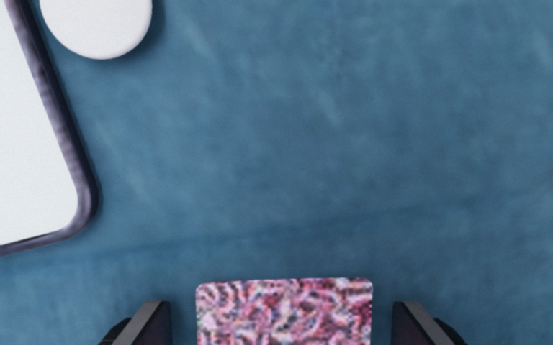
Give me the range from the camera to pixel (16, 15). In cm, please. 8.4 centimetres.
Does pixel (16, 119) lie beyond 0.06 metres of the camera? Yes.
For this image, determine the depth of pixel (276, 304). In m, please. 0.102 metres.
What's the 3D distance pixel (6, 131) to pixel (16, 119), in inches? 0.2 inches.
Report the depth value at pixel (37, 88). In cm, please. 8.8 centimetres.
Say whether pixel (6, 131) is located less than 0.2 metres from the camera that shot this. Yes.
